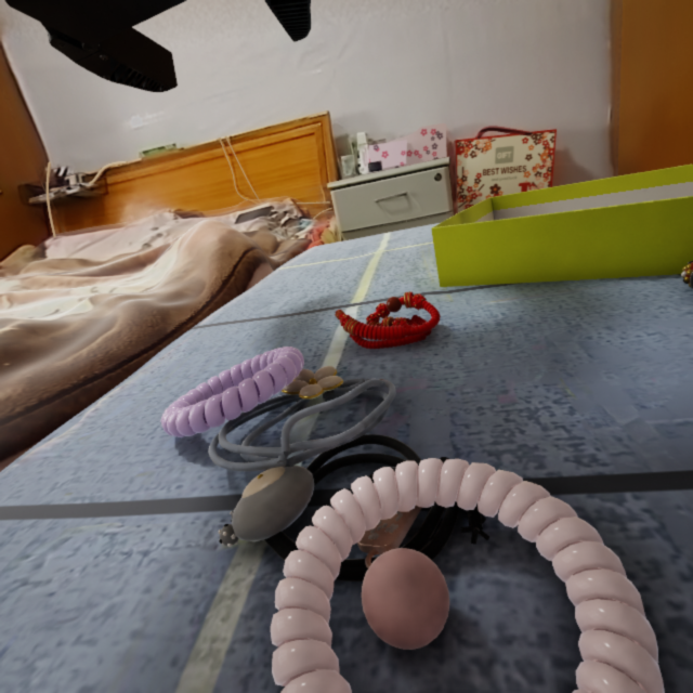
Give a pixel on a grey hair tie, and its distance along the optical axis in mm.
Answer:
(339, 390), 148 mm

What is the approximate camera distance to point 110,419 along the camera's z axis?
0.176m

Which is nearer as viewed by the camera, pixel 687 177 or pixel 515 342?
pixel 515 342

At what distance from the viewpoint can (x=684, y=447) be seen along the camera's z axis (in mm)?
98

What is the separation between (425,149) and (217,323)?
1574mm

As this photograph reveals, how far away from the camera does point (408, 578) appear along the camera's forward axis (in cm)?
6.5

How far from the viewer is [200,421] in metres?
0.128

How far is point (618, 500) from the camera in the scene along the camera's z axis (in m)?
0.087

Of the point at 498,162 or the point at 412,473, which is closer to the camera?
the point at 412,473

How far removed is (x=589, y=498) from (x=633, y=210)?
0.165m

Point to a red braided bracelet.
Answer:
[412,332]

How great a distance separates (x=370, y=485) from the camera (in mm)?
82

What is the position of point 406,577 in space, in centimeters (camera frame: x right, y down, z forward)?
(0.9, 3.5, 6.5)

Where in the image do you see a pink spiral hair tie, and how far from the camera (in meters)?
(610, 641), 0.055 meters

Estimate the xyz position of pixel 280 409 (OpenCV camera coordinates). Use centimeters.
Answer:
(-2.4, 2.3, 15.4)

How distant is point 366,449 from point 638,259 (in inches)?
6.89

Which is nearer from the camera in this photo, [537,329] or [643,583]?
[643,583]

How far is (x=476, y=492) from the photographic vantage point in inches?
3.09

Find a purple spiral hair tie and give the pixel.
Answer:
(224, 402)

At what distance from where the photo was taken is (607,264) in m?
0.213

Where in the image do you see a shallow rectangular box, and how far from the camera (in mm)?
(520,227), 225 mm

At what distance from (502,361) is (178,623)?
127 mm
